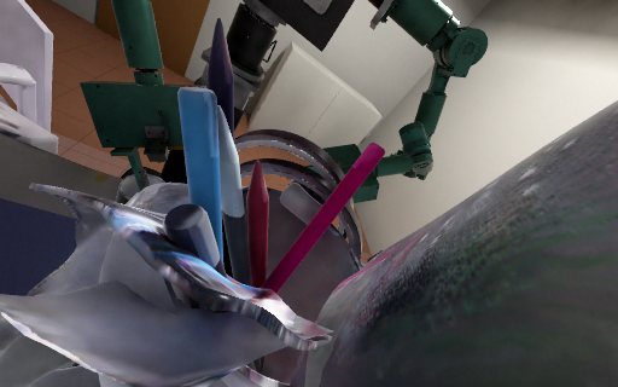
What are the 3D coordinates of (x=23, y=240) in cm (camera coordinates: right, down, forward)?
(-15.4, 2.5, 12.8)

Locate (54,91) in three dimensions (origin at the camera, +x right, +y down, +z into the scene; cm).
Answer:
(-162.6, -65.3, 152.0)

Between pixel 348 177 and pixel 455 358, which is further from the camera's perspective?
pixel 348 177

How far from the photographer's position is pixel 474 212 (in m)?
0.046

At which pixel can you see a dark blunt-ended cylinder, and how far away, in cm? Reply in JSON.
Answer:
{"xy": [193, 232], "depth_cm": 3.9}

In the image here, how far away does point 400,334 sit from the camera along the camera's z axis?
0.038 meters

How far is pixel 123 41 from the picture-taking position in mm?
308

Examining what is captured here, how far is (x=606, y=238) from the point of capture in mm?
25

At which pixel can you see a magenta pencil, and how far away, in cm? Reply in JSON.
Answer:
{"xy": [333, 201], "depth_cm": 9.0}

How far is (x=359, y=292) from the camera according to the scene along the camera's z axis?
58 millimetres

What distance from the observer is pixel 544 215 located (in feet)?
0.105

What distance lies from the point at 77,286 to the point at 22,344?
29 millimetres

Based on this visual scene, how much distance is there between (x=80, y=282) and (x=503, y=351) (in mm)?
115

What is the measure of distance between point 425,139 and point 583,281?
57.1 centimetres

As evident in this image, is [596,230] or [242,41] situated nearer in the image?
[596,230]

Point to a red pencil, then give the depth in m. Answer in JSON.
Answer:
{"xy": [257, 221], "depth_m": 0.079}

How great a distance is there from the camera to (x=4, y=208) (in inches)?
5.20

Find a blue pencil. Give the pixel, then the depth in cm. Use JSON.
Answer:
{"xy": [198, 156], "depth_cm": 4.9}

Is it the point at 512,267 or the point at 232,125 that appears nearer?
the point at 512,267

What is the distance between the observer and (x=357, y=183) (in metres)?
0.089

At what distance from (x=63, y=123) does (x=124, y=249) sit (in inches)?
78.25
